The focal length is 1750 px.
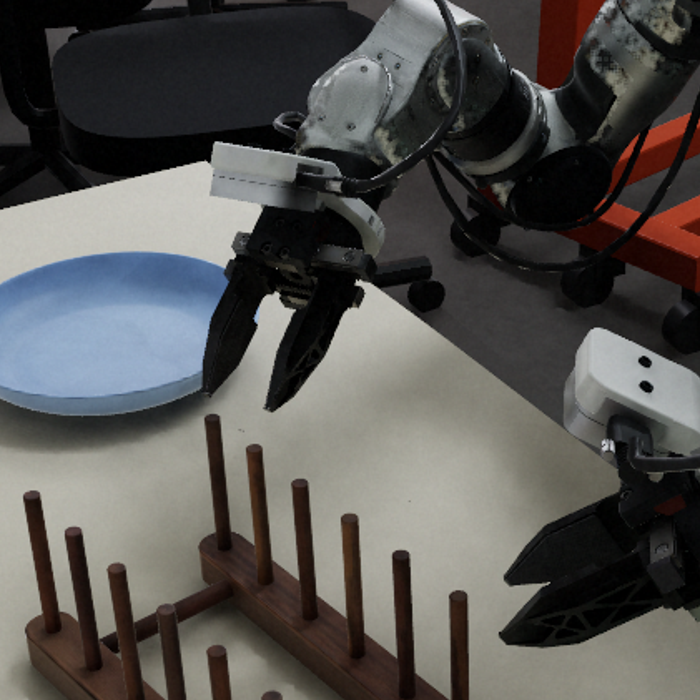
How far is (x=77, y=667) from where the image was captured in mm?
822

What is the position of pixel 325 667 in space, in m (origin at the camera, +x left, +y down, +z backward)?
(0.012, 0.150, -0.825)

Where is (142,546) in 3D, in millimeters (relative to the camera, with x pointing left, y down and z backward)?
(111, 105, -936)

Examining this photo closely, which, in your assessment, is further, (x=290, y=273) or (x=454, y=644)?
(x=290, y=273)

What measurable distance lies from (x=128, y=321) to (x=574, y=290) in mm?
1680

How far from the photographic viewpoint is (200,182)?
1.349 meters

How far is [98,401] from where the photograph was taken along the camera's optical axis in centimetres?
102.0

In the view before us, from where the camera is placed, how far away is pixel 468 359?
109.2 cm

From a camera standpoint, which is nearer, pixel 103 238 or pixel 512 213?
pixel 512 213

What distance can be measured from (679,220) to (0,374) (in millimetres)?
1765

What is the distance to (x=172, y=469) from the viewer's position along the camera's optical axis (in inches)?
39.34

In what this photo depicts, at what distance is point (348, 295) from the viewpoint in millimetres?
895

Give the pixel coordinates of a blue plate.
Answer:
(113, 351)

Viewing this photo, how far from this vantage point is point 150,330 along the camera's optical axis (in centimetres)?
113.5

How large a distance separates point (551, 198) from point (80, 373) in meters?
0.310

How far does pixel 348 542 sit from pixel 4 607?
0.213m

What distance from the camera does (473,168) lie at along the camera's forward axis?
1.017 meters

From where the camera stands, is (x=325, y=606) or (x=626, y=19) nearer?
(x=325, y=606)
